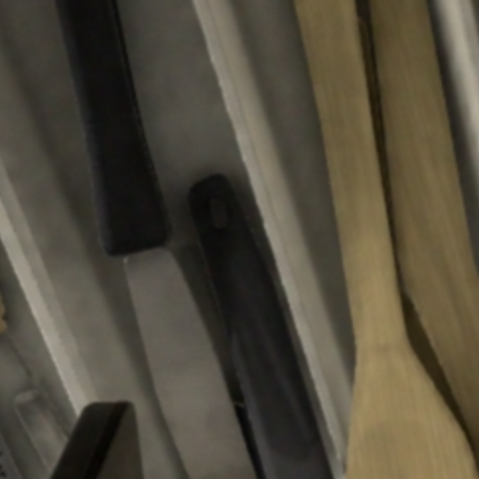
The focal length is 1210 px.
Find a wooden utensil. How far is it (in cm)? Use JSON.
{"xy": [462, 332], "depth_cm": 50.9}
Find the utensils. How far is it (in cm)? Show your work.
Position in the image: (190, 306)
Edge pixels: (128, 281), (253, 234)
Size in the image = √((253 - 128)² + (281 - 234)²) = 134 px
Real size ≈ 5.5 cm
Depth = focal length × real size / size in the image = 1210 × 5.5 / 134 = 49.7 cm
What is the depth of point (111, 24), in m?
0.45
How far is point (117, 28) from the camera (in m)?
0.48
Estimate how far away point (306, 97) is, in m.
0.51
